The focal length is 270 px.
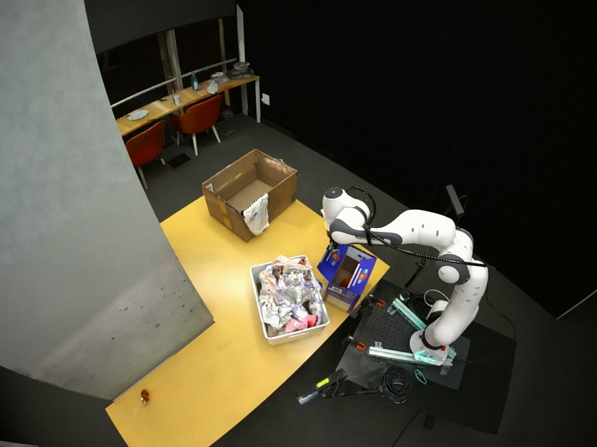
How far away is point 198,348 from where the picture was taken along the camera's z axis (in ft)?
3.874

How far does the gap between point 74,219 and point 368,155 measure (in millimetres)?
2859

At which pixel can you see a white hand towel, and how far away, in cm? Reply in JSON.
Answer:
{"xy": [255, 222], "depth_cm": 150.2}

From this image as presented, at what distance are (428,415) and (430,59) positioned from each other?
9.064ft

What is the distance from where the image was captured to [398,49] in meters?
1.936

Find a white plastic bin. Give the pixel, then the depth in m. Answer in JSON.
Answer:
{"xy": [258, 287], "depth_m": 1.419}

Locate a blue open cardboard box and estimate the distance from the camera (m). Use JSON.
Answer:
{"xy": [356, 263], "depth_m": 1.413}

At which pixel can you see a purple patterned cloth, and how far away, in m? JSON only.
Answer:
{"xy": [292, 283], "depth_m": 1.269}

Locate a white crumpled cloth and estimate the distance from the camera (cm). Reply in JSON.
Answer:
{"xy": [267, 306], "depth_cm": 118.7}

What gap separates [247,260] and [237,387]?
0.704 m

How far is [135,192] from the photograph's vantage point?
577 mm

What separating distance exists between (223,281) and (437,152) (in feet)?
7.035

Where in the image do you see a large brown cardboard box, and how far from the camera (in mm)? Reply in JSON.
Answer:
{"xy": [225, 199], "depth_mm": 1793}

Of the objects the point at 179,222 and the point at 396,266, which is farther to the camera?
the point at 396,266

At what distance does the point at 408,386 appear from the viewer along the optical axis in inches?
41.86

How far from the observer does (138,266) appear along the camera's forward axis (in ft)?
2.320

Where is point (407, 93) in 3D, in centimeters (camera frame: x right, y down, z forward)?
(98.9, -117.5, 214.7)

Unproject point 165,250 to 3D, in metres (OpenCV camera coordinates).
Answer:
(-0.405, 0.082, 0.766)

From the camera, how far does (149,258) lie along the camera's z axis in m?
0.728

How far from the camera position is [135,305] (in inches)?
30.68

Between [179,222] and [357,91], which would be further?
[357,91]

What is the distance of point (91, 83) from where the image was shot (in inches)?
13.92

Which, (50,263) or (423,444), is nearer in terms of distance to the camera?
(50,263)
